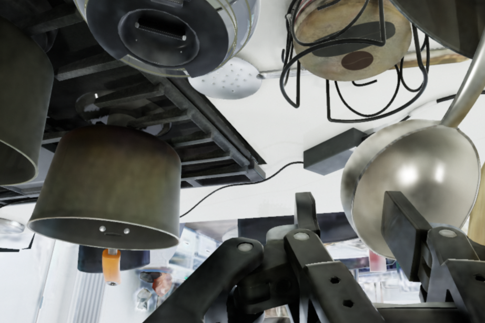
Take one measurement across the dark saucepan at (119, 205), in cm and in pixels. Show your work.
True span: about 17.3 cm
Opposite edges: (46, 176), (179, 229)
Span in pixels = sqrt((179 - 46)^2 + (229 - 176)^2) = 143 px
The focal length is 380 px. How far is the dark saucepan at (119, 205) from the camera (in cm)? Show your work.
Distance = focal length * true span / span in pixels = 380 * 17.3 / 143 = 46.0 cm
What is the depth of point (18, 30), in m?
0.328
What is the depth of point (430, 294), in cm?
11.8
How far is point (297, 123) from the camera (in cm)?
53.9
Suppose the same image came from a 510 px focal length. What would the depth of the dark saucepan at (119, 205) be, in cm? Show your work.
Distance = focal length * true span / span in pixels = 510 * 17.3 / 143 = 61.7 cm
